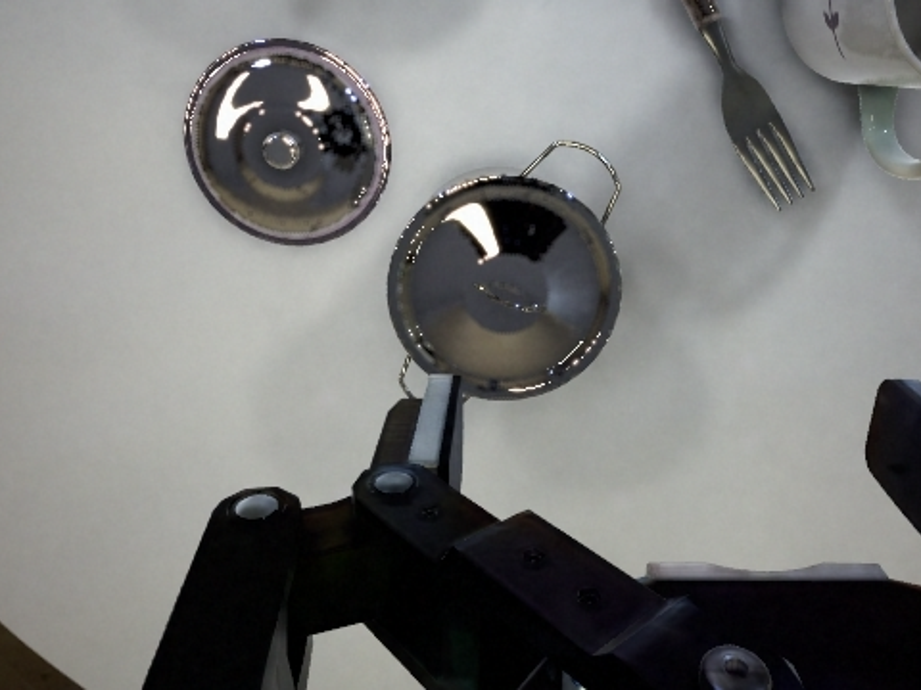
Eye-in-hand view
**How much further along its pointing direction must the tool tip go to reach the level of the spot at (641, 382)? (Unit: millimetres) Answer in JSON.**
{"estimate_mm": 223}

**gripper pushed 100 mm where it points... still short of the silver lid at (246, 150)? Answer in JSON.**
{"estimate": true}

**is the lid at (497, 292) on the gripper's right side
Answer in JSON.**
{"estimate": false}

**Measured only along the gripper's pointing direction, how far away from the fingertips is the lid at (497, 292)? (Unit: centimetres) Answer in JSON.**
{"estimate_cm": 15.4}

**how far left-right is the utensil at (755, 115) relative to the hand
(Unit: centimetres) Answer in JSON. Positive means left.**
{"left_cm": -8.7}

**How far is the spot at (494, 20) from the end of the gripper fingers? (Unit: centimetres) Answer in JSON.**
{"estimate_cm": 24.2}

